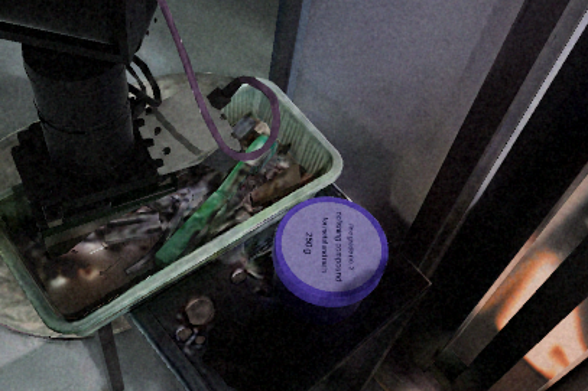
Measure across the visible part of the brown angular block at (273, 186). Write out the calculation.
Real size ≈ 5.4 cm
Endpoints: (249, 198), (300, 173)
Size in the image = √((300 - 249)² + (198 - 173)²) = 57 px
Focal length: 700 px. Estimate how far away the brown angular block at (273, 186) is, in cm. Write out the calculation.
Distance = focal length · real size / size in the image = 700 · 5.4 / 57 = 66.3 cm
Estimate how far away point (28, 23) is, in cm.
37.1
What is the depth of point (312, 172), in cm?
66.8
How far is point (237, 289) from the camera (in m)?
0.608
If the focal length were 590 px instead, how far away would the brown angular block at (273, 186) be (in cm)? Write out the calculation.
Distance = focal length · real size / size in the image = 590 · 5.4 / 57 = 55.9 cm
